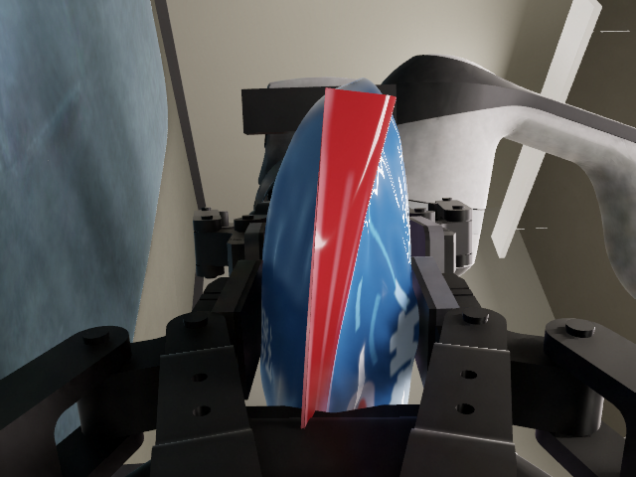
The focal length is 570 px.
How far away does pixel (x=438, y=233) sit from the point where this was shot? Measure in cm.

19.7 cm

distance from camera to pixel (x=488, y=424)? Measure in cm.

7.3 cm

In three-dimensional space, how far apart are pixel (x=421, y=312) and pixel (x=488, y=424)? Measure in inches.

2.3 in

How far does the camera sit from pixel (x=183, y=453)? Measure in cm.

6.6 cm

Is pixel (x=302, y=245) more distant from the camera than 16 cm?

no

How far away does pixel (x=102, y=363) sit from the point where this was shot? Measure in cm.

10.4 cm

